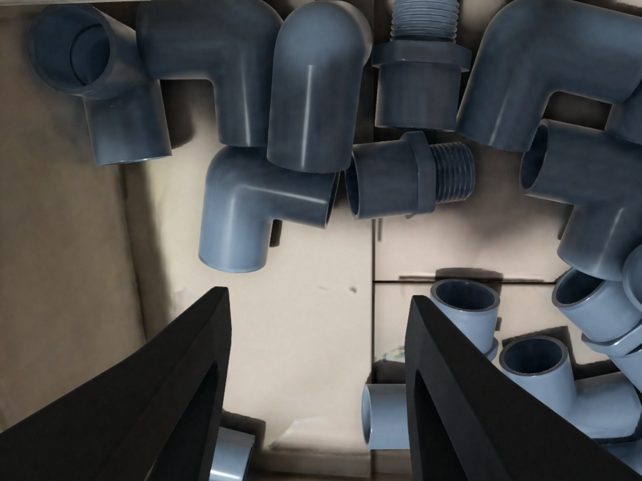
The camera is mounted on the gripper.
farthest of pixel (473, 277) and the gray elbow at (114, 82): pixel (473, 277)
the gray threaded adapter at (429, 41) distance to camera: 17.4 centimetres
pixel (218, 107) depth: 18.7 centimetres
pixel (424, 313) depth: 10.2 centimetres
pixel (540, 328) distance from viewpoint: 23.5 centimetres
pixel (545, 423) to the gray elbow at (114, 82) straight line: 15.2 centimetres
